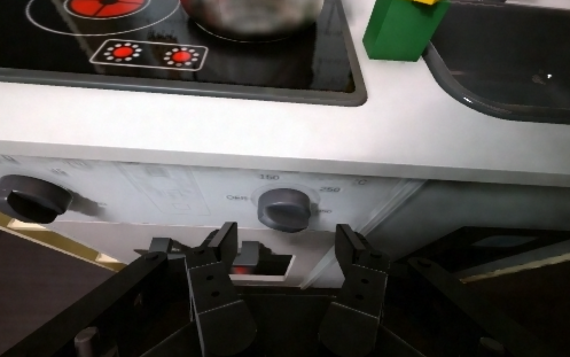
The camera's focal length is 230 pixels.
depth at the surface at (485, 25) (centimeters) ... 25.0
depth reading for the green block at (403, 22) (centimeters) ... 15.1
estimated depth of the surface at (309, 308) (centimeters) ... 7.2
